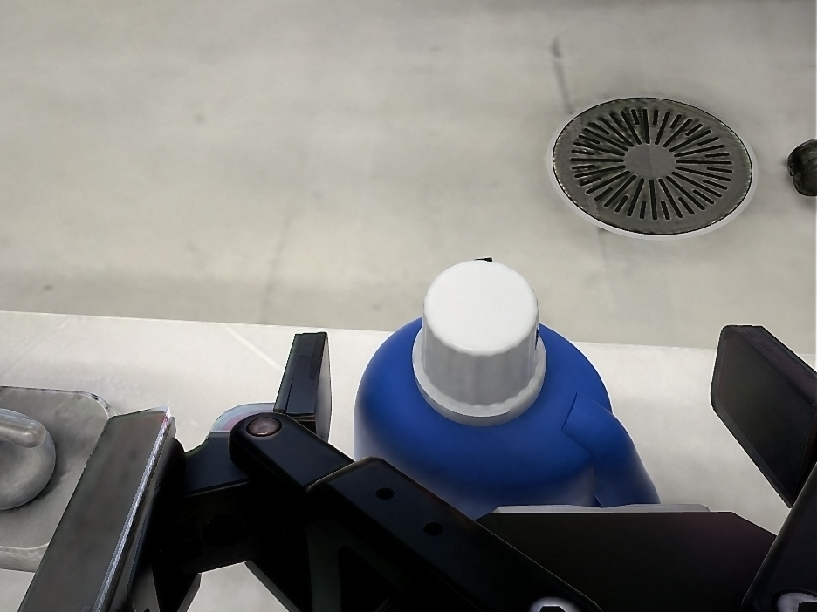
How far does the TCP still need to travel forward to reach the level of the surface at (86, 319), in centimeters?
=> 10.3 centimeters
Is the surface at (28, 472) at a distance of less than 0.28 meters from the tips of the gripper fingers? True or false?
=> true
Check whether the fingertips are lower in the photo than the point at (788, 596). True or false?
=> false
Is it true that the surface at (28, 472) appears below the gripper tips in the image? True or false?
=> true
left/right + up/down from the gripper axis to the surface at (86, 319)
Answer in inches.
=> left: 5.8 inches, then down: 1.6 inches
